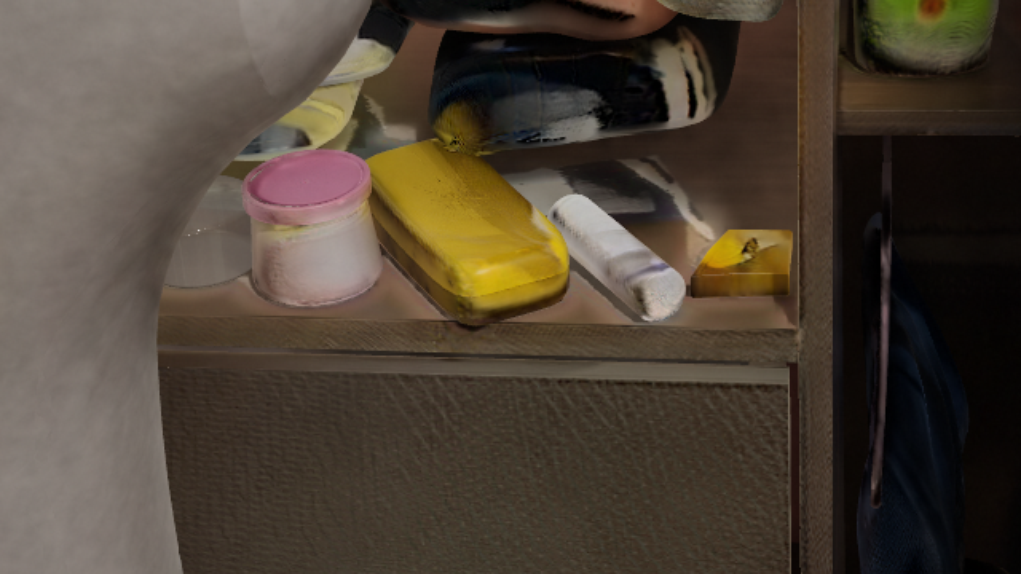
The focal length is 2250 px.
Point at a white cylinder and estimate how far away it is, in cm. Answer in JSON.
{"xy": [602, 252], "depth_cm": 115.3}
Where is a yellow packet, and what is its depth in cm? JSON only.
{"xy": [720, 270], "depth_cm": 114.9}
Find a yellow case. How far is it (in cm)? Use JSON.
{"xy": [425, 224], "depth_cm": 117.0}
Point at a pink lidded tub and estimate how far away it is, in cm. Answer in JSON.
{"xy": [315, 259], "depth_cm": 115.6}
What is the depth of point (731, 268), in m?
1.15
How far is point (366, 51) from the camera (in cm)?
123.1
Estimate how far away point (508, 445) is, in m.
1.17
